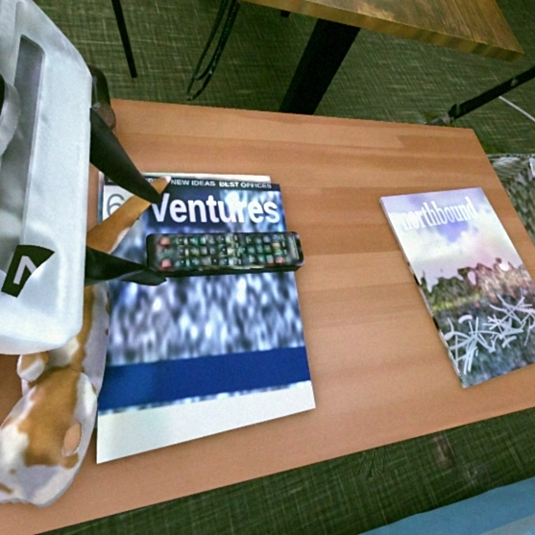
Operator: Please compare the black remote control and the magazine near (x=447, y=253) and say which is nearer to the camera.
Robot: black remote control
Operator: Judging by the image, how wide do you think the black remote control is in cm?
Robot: 4.5
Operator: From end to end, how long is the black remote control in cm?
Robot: 16.4
